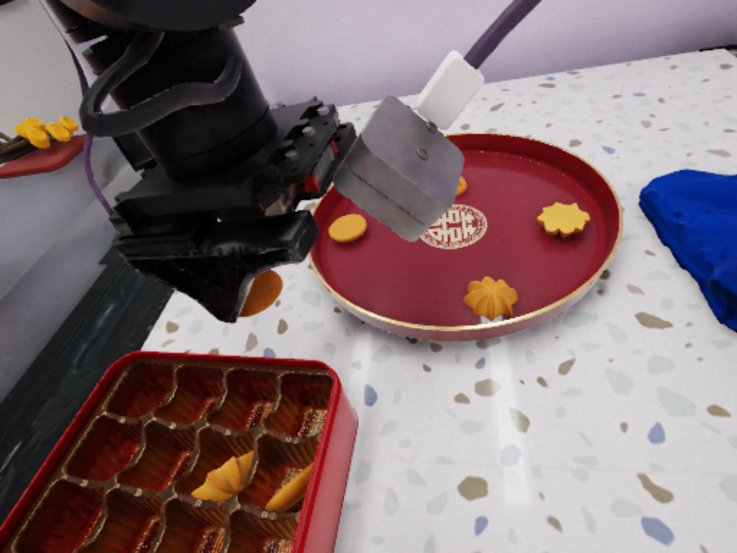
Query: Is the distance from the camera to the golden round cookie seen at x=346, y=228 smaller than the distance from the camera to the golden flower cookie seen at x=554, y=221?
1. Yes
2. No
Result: 2.
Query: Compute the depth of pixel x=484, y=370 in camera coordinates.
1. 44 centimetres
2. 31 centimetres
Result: 2.
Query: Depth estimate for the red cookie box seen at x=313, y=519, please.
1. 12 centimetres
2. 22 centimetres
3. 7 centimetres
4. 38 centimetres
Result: 2.
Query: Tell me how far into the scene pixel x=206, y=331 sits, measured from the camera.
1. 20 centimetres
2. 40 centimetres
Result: 2.
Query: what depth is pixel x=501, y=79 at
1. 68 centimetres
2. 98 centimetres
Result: 1.
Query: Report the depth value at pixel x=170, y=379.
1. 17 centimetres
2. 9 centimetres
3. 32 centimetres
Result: 3.
